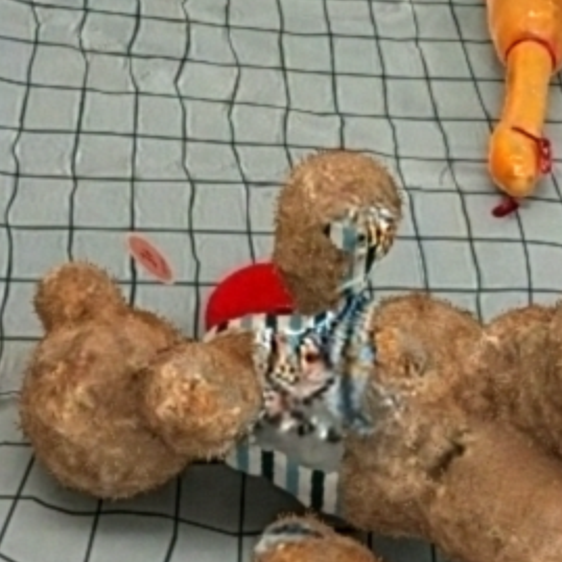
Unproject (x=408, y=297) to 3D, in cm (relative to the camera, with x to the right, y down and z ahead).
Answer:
(6.9, 0.9, 67.5)

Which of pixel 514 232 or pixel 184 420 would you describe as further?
pixel 514 232

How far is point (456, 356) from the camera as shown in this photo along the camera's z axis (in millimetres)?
642

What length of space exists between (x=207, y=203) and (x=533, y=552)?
372 mm

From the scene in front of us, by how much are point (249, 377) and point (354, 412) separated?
0.181 feet

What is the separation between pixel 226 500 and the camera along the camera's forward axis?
0.706 metres

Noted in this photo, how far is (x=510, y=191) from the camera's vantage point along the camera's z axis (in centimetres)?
87.3

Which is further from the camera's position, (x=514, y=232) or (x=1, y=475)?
(x=514, y=232)

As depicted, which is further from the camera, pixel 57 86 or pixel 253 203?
pixel 57 86

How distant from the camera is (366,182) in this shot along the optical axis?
0.647 metres

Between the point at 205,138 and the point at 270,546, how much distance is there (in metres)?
0.354

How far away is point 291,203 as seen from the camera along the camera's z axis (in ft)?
2.139

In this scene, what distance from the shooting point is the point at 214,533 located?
0.692 metres

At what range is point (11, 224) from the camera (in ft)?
2.720

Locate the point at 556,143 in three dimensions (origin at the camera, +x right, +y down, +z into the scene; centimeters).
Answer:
(20.6, -10.3, 93.3)

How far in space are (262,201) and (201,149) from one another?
6.3 cm

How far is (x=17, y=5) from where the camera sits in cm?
97.7
